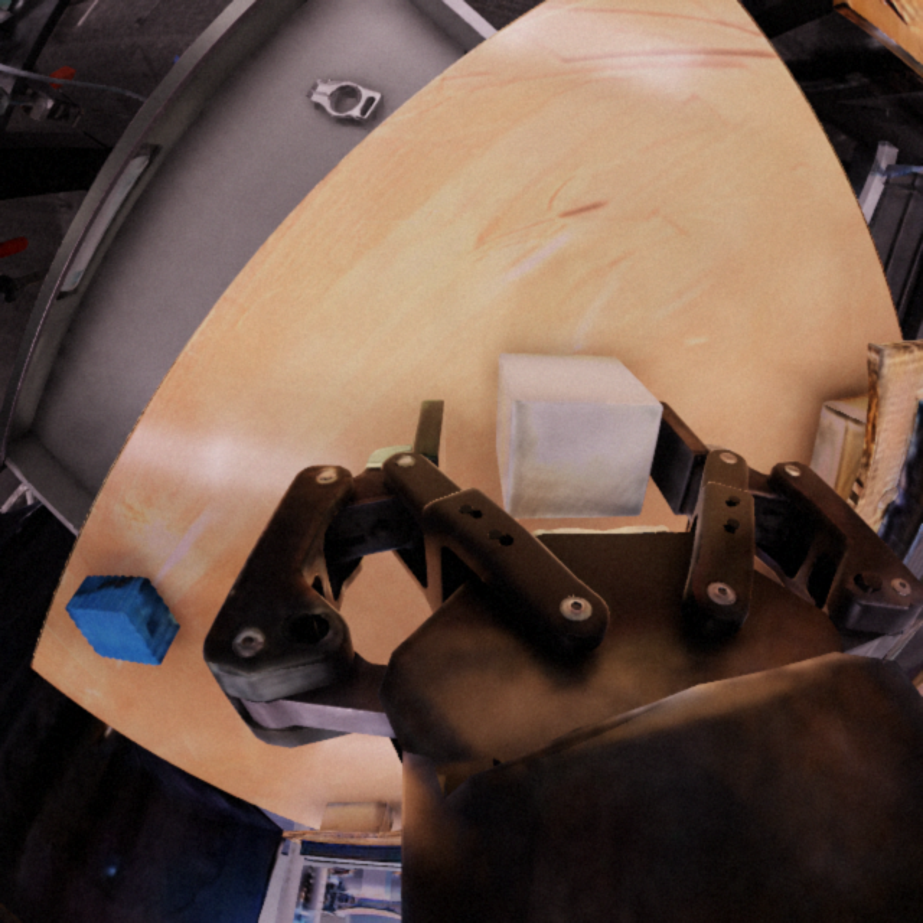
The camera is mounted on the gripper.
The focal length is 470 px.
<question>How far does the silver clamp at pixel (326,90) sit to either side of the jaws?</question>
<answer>left: 0.125 m</answer>
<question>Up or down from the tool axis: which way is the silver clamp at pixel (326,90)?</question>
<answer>up</answer>
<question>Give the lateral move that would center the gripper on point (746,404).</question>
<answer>right: 0.096 m</answer>
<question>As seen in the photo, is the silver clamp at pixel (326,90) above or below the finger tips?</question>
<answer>above</answer>
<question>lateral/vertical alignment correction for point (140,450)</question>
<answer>left: 0.182 m / down: 0.022 m</answer>
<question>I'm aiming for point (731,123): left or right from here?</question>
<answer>right</answer>
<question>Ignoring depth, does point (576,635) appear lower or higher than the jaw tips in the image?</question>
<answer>lower</answer>
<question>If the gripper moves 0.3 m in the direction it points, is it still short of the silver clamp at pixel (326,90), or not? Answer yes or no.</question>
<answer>no</answer>
